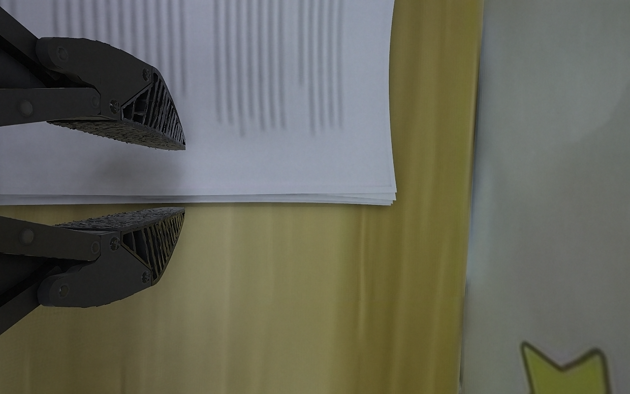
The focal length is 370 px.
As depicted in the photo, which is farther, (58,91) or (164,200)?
(164,200)

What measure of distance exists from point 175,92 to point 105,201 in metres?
0.075

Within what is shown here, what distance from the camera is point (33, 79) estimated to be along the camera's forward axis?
10.3cm

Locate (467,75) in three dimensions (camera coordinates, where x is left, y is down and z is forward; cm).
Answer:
(-11.8, -9.3, 28.7)

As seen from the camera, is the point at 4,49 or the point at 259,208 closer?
the point at 4,49

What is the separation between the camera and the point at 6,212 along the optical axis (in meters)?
0.207

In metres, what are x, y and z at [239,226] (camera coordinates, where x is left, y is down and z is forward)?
(0.049, 0.019, 0.244)

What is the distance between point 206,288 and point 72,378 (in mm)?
90

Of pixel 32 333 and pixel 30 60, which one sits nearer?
pixel 30 60

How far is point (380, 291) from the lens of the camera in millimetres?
274

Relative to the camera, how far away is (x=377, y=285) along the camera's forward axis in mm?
273

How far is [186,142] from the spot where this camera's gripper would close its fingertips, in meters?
0.032

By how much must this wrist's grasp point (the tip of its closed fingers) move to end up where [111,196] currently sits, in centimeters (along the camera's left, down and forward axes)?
(4.5, 0.9, 1.8)

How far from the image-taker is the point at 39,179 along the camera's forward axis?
0.654 ft

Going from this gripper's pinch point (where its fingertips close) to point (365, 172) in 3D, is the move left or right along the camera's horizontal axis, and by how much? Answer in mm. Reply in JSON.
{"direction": "right", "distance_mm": 107}

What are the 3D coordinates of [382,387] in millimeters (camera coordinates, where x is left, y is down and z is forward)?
(-50, 142, 278)

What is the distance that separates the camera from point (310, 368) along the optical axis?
0.859ft

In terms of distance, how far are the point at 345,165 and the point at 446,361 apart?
0.177 m

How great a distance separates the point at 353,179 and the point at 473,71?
13.4 centimetres

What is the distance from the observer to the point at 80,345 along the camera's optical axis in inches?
8.69

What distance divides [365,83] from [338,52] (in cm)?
2.7

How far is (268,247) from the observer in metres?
0.249

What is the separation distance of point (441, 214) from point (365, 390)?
0.142 metres

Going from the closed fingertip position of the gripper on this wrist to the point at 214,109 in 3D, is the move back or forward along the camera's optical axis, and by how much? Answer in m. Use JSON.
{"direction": "forward", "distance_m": 0.026}

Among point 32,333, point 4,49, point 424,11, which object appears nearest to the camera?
point 4,49

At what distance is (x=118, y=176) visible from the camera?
0.210 metres

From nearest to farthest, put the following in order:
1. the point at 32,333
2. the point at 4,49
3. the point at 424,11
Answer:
the point at 4,49, the point at 32,333, the point at 424,11
